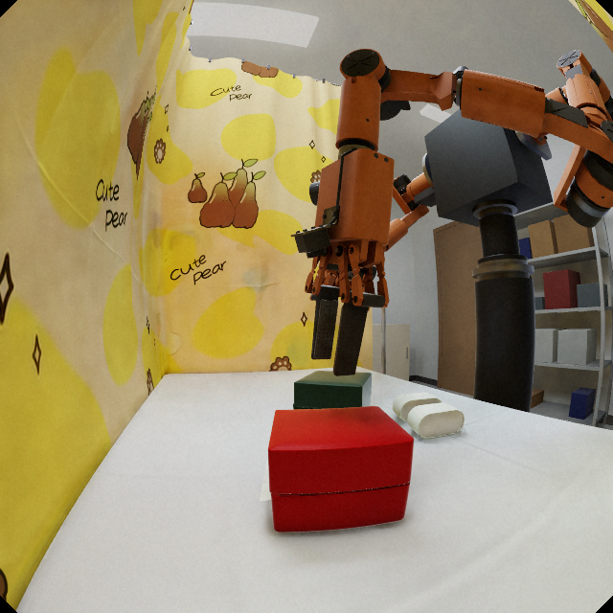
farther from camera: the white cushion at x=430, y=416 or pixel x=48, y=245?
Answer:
white cushion at x=430, y=416
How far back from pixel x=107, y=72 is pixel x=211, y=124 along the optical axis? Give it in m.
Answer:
0.671
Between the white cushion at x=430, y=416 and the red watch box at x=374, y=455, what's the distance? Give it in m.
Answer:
0.208
